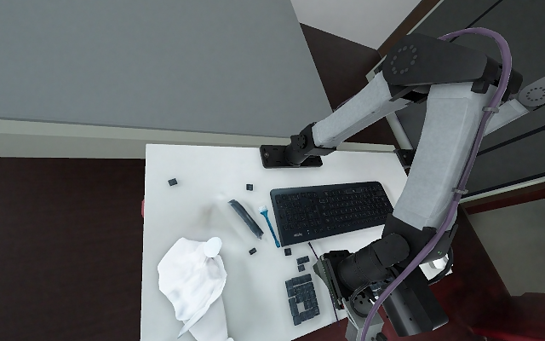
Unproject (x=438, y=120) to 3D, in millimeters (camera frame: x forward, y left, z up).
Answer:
(259, -204, 61)

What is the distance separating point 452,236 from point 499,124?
643mm

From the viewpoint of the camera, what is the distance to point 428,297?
0.29 metres

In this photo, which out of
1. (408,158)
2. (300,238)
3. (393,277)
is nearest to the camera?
(393,277)

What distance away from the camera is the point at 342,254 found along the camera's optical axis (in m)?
0.44

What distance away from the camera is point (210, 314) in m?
0.37

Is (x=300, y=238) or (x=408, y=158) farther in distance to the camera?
(x=408, y=158)

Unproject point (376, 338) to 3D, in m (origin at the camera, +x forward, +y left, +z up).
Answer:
(0.360, -0.178, -0.286)

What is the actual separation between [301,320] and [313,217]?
0.23 metres

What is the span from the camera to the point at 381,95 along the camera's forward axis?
32.7 centimetres

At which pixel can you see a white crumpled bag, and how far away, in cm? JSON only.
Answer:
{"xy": [180, 281], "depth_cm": 36.7}

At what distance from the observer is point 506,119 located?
25.43 inches

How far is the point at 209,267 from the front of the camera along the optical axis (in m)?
0.40

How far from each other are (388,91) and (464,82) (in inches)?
3.67

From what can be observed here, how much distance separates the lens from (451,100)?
242 millimetres

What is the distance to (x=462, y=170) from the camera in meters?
0.25

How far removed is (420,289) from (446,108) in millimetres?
245

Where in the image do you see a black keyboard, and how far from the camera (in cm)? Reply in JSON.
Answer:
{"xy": [342, 215], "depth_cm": 60.4}

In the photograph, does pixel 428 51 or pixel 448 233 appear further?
pixel 448 233
